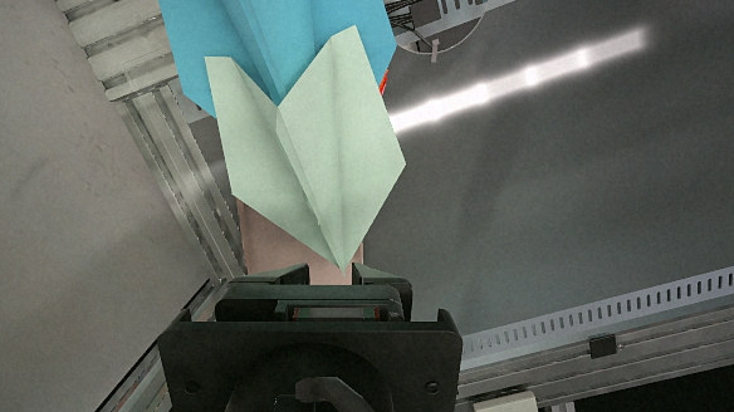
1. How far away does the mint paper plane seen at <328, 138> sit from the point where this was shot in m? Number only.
0.230
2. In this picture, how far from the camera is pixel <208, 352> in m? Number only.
0.105
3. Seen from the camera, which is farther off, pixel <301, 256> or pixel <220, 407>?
pixel <301, 256>
